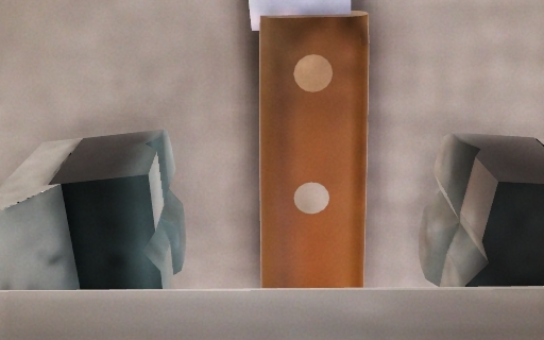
Operator: With 5 centimeters more along my pointing direction, would I still be short of pixel (141, 121)?
Robot: Nope.
Operator: Left or right of the claw is pixel (533, 13)?
Robot: Right!
Operator: Compute the distance along the gripper's forward axis from the finger tips to pixel (6, 125).
Robot: Estimated 2.4 centimeters.
Operator: Sighting down the gripper, is pixel (141, 121) within 1 centimeter of that line?
Robot: Nope.
Operator: Pixel (6, 125) is the target. How far do I shift sideways and vertically to align?
Robot: Shift 5.1 centimeters left and 0.1 centimeters up.
